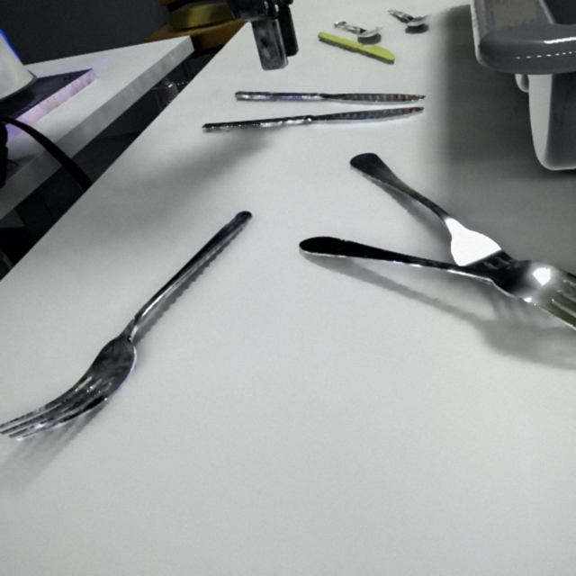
**Compare the silver fork at pixel (119,348) with the point at (287,39): which one is closer to the camera?**
The silver fork at pixel (119,348) is closest.

**Find the depth of the silver knife at pixel (283,121).**
46.8 centimetres from the camera.

**what depth is the yellow knife at pixel (387,55) at**
About 54.9 centimetres.

**If I'm looking through this camera, how far away is the point at (3,40)?**
59.5 centimetres from the camera.

**From the camera, how far is the point at (196,11)?**
178.4 centimetres.

